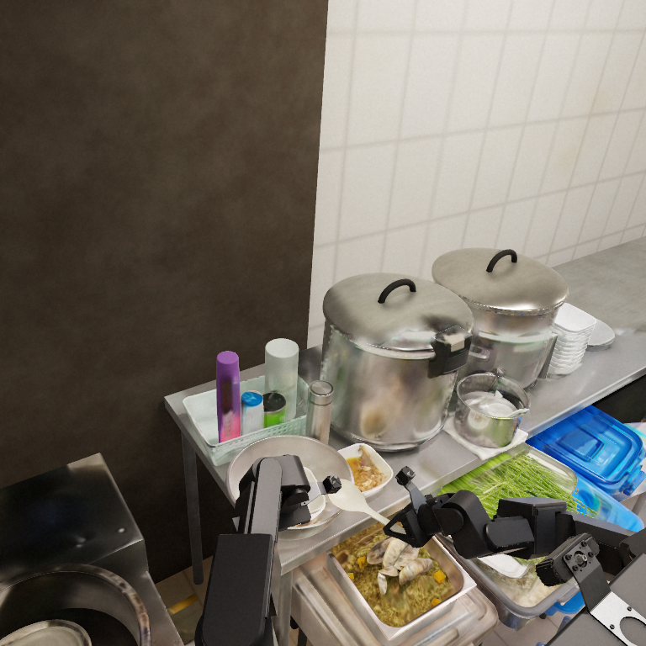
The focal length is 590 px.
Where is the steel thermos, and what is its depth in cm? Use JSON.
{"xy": [315, 407], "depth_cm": 145.2}
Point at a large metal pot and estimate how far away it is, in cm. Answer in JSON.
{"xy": [402, 393], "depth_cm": 147.1}
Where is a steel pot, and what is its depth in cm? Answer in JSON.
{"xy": [483, 430], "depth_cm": 160.5}
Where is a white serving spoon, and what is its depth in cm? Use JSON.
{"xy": [344, 500], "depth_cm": 124.7}
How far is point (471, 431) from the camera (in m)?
1.63
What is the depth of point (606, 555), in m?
1.00
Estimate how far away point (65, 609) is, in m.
1.13
